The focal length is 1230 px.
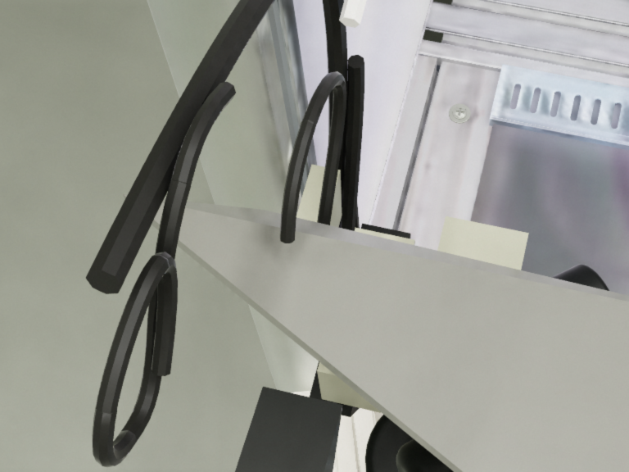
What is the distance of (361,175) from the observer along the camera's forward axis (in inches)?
26.51

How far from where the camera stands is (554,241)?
733 mm

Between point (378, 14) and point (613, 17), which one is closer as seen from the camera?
point (378, 14)

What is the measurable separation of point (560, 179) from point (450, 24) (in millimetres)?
129

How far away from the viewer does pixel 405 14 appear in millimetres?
702

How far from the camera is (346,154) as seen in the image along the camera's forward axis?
1.418 ft

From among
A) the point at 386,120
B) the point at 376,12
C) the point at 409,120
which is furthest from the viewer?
the point at 409,120

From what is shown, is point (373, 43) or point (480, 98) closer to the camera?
point (373, 43)

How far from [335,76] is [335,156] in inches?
1.37

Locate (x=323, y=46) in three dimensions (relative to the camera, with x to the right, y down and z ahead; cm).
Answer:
(0.3, -7.5, 49.1)

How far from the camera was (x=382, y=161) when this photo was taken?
749mm

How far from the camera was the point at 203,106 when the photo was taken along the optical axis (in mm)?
238

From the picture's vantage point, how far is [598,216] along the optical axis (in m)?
0.737

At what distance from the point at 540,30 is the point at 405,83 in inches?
3.80

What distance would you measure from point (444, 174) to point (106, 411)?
558 mm

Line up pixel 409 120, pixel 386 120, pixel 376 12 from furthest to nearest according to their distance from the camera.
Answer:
pixel 409 120 > pixel 386 120 > pixel 376 12

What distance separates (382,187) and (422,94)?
0.228 feet

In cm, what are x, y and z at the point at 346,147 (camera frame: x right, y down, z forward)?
(1.1, -3.1, 43.1)

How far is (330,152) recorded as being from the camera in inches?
14.19

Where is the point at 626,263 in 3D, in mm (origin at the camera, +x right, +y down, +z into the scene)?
(183, 16, 724)

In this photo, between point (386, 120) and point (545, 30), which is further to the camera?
point (545, 30)

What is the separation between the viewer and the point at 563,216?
0.739 meters

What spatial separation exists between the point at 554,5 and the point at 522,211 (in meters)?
0.149
